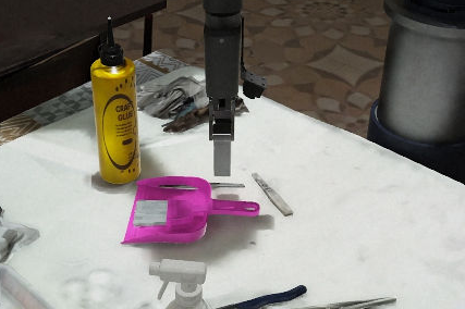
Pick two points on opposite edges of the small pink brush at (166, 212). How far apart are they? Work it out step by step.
Actual span: about 8.6 cm
Edges: (135, 212), (198, 212)
Span in the image = 198 - 135 = 63 px
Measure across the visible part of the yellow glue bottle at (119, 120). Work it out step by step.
Actual span: about 6.0 cm
Edges: (94, 122), (138, 119)
Span in the image = sqrt((138 - 94)^2 + (122 - 119)^2) = 44 px
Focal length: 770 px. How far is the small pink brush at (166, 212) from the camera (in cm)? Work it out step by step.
Depth = focal length * actual span / span in the image = 770 * 8.6 / 63 = 105.1 cm
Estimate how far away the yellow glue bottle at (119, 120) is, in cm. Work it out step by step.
Depth = focal length * actual span / span in the image = 770 * 6.0 / 44 = 105.0 cm
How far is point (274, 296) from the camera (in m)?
0.920
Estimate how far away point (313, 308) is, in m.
0.910
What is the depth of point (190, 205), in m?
1.055
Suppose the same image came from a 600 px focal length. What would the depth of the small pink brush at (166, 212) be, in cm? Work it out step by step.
Depth = focal length * actual span / span in the image = 600 * 8.6 / 63 = 81.9 cm
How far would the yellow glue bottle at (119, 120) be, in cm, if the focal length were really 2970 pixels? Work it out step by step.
Depth = focal length * actual span / span in the image = 2970 * 6.0 / 44 = 405.0 cm
